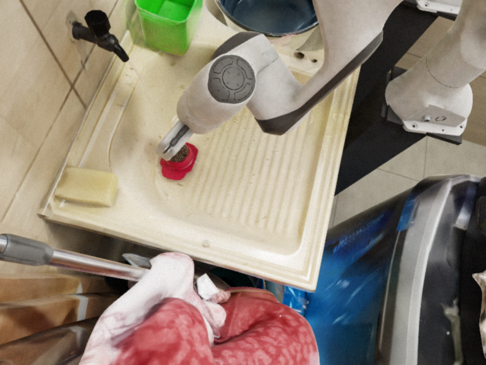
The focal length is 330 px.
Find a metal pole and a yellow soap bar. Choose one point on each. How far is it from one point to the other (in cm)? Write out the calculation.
Metal pole: at (33, 252), depth ≈ 31.3 cm
Yellow soap bar: at (102, 193), depth ≈ 64.1 cm
Gap across the image ≈ 8.6 cm
Depth gap = 64.1 − 31.3 = 32.8 cm
Total distance = √(gap across the image² + depth gap²) = √(8.6² + 32.8²) = 33.9 cm
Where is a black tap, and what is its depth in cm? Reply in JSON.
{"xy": [112, 41], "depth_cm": 56.2}
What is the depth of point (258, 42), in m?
0.524
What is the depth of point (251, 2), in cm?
113.8
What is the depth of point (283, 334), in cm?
58.5
